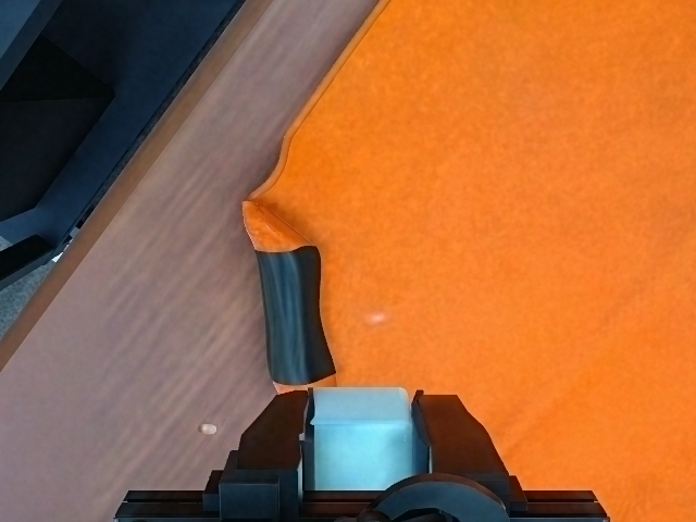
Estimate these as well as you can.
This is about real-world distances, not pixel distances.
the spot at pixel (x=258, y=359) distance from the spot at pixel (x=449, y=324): 70 millimetres.
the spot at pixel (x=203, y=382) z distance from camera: 278 millimetres.
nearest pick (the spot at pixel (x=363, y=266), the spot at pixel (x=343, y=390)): The spot at pixel (x=343, y=390).
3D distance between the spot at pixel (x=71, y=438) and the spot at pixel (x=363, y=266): 127 millimetres.
